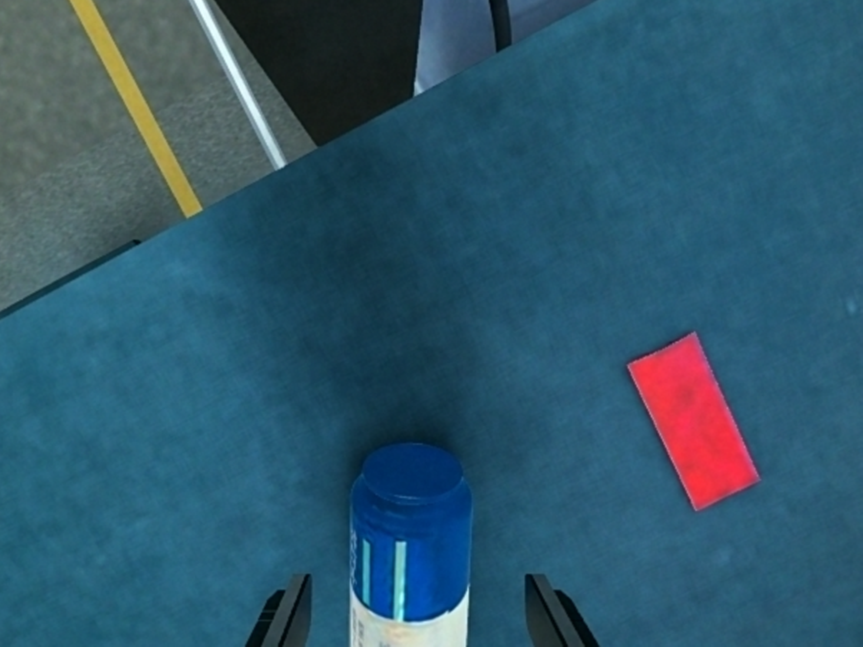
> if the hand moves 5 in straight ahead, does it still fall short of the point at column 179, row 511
Nope.
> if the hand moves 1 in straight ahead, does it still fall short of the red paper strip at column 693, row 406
Yep.
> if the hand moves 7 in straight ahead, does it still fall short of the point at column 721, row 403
Nope.
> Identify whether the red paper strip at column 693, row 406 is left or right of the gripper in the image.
right
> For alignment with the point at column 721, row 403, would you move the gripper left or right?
right
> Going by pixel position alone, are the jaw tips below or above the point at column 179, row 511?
Below.
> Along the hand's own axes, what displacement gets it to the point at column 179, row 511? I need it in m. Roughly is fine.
0.15 left, 0.01 down, 0.08 forward
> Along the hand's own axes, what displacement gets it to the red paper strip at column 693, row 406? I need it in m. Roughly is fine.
0.18 right, 0.06 up, 0.08 forward
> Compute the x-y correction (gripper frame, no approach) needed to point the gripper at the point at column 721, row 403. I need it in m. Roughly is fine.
0.19 right, 0.06 up
